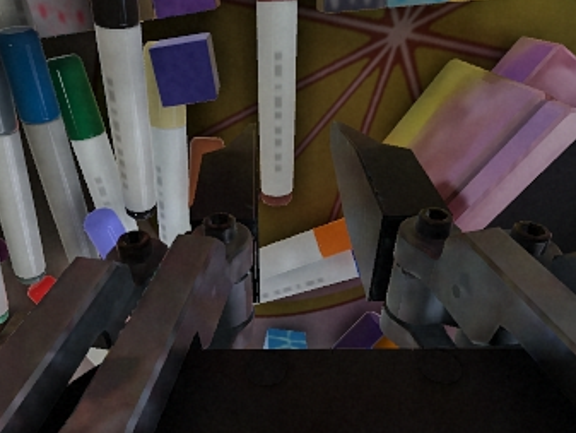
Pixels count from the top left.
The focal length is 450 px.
Input: What is the distance between the camera and the black capped marker at (118, 5) (centimetres)?
Output: approximately 13.4 cm
Input: Estimate the camera's range to the grey capped marker at (2, 151). Answer in centimetres.
Output: approximately 16.0 cm
Input: distance camera the point at (458, 60)
Answer in centimetres.
Output: approximately 17.8 cm
Input: Please tell me the depth of the reddish brown capped marker at (279, 177) as seen from the camera. Answer in centimetres.
Output: approximately 18.3 cm
Input: Camera-to-point at (178, 223) range (centimetres)?
Output: approximately 18.9 cm
Input: How much distance lies between the black capped marker at (118, 5) and the grey capped marker at (2, 151), point to point (centimetres)?
Output: approximately 7.2 cm
